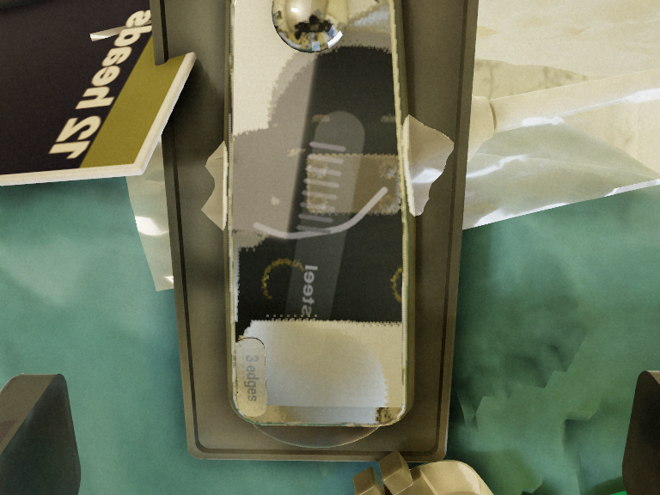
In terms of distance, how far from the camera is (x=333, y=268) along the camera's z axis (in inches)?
5.40

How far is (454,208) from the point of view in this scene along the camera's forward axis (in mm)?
139

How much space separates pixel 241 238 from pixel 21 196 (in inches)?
2.43

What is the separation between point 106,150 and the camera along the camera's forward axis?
0.117 meters

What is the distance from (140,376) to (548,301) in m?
0.098

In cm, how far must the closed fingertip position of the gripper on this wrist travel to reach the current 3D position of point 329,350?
2.5

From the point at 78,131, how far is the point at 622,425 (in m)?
0.139

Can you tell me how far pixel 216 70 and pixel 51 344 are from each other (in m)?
0.081

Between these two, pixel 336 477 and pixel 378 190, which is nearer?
pixel 378 190

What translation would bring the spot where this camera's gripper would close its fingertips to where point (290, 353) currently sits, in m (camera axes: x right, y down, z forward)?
(-0.012, 0.000, 0.025)

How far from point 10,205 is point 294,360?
78 mm

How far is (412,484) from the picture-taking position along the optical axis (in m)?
0.148

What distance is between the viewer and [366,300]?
13.9cm

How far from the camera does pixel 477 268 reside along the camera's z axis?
0.162 m

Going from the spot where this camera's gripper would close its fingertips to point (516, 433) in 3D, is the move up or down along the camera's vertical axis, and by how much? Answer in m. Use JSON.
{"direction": "down", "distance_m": 0.022}

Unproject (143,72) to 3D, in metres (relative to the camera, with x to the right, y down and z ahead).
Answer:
(-0.035, -0.033, 0.130)

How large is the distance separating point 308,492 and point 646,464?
0.089 m

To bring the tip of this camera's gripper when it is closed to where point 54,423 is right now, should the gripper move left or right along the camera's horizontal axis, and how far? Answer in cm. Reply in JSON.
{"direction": "left", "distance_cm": 4.3}

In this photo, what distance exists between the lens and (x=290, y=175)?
0.131m

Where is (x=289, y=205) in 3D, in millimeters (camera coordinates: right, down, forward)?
(-8, -8, 133)

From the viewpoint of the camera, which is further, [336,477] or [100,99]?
[336,477]

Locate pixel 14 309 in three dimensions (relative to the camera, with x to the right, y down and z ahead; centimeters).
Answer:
(-7.6, 1.5, 16.7)

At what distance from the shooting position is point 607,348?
15.9 centimetres

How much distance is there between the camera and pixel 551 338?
0.162m

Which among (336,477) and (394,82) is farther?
(336,477)
